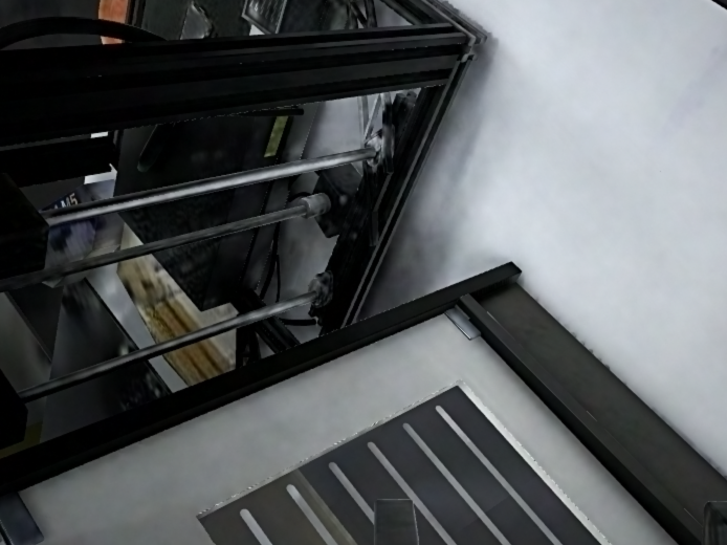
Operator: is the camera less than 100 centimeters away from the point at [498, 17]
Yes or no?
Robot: yes
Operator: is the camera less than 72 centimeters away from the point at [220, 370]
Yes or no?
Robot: no
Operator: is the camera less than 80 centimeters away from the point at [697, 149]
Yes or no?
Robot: yes
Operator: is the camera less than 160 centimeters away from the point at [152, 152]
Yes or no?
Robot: yes
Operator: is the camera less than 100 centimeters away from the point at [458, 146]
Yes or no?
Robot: yes
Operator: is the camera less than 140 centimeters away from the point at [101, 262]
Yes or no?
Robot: yes
